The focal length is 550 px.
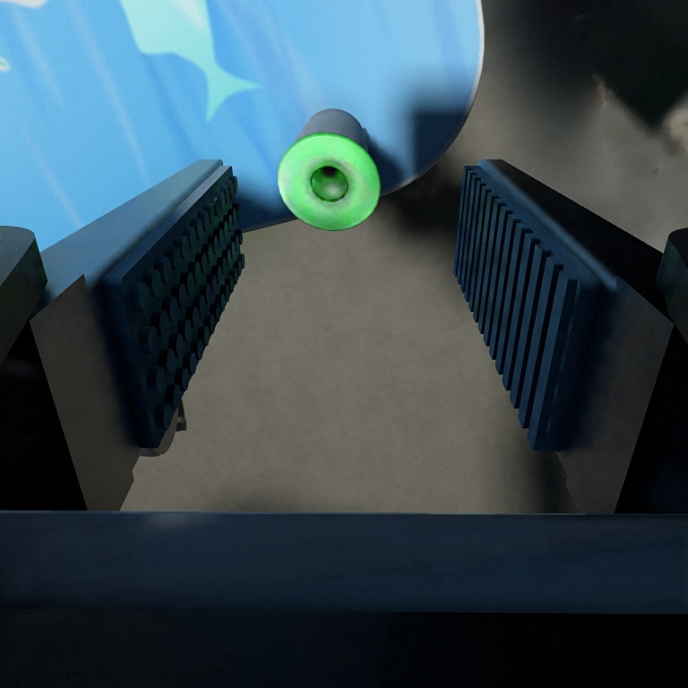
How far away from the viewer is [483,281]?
9.2 centimetres

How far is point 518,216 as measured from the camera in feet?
0.246

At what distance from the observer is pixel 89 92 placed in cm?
16.6

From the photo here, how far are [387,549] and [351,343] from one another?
0.801 metres

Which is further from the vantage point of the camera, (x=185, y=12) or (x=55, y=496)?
(x=185, y=12)

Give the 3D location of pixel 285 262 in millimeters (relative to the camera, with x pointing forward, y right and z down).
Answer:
(767, -82, -113)

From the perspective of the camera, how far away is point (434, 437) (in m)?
0.906

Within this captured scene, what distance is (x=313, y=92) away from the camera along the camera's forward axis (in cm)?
16.5

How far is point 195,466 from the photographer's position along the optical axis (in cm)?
94.1

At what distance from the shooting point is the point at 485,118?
0.676 meters

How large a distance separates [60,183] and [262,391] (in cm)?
70.2

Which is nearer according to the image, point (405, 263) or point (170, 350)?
point (170, 350)

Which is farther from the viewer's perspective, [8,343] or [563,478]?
[563,478]

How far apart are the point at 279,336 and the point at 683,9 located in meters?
0.634

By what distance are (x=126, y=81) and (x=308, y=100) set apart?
0.178 ft

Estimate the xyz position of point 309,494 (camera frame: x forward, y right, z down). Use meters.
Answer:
(0.968, -0.061, 0.265)

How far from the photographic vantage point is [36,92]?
6.53 inches
